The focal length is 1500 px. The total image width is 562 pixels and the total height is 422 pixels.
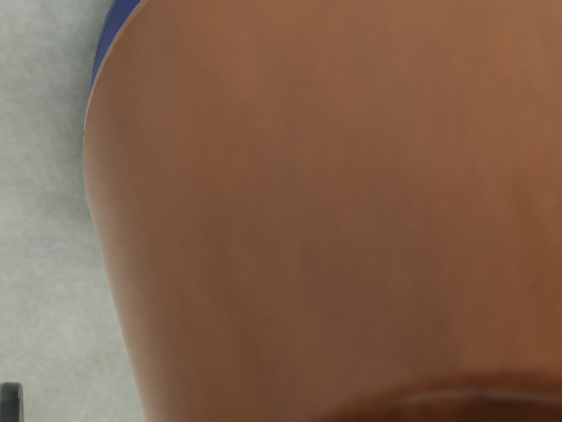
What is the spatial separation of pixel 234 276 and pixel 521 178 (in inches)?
1.22

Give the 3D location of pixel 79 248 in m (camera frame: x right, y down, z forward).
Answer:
(-0.033, 0.006, 0.244)

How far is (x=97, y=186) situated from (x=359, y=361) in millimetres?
68

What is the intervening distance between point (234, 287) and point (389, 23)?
0.039m

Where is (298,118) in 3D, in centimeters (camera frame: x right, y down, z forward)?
(0.2, -1.0, 16.4)

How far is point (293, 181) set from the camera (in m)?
0.158

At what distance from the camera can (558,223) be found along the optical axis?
153 millimetres

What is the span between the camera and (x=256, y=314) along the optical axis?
0.490 feet

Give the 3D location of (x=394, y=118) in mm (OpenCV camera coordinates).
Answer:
(12, -10, 161)

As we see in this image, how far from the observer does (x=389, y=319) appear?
5.55 inches

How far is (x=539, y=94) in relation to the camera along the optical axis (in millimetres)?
169

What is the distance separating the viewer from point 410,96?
0.163 m

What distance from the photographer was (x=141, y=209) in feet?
0.579

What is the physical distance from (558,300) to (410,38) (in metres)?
0.041

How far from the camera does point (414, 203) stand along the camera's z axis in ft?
0.496

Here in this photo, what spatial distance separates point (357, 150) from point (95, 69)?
0.069 meters

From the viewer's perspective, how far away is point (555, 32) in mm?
182
